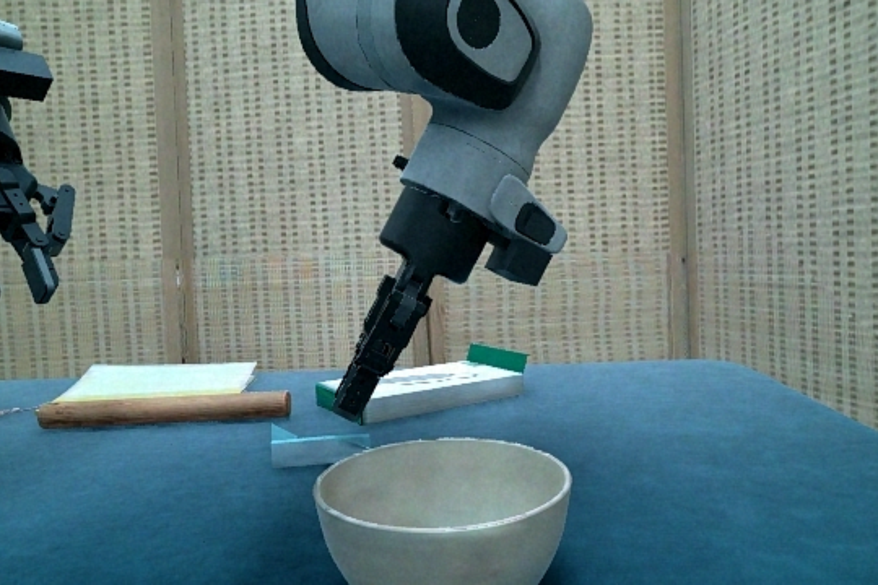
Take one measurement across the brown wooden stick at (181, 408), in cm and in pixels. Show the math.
Actual span ≈ 24.5 cm
Edges: (37, 416), (290, 403)
Span in pixels = √((290 - 37)² + (416 - 403)²) = 253 px
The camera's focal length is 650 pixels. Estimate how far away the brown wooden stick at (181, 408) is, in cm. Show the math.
Depth = focal length × actual span / span in pixels = 650 × 24.5 / 253 = 62.9 cm
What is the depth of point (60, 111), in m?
1.263
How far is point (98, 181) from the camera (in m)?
1.272
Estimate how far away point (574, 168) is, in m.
1.241
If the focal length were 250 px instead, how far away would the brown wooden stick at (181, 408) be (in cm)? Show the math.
Depth = focal length × actual span / span in pixels = 250 × 24.5 / 253 = 24.2 cm
